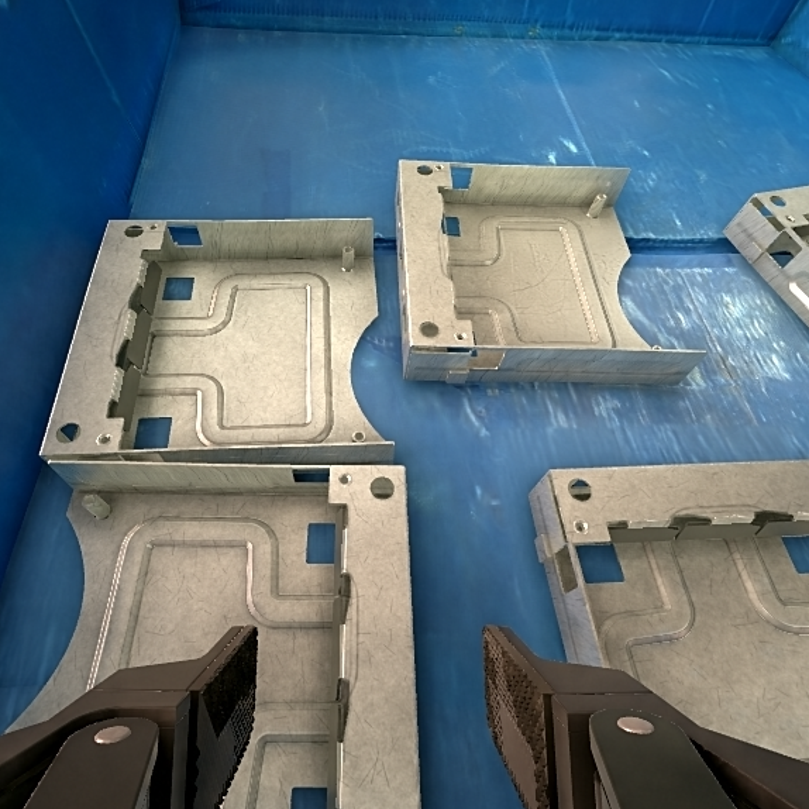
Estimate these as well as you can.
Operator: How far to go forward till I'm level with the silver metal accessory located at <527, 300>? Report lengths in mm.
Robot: 103 mm.
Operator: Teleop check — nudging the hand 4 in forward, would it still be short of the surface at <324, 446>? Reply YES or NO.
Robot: NO
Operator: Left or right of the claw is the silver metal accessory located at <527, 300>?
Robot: Looks like right.
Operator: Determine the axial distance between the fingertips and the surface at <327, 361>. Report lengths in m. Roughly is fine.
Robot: 0.09 m ahead.
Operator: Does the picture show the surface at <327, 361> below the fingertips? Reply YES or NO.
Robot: NO.
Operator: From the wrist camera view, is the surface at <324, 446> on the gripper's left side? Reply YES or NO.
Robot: YES
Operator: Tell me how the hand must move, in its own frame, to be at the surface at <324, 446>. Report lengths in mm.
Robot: The gripper should go 14 mm left, 54 mm up and 48 mm forward.
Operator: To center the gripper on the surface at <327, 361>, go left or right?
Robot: Left.
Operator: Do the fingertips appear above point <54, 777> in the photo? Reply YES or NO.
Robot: YES.
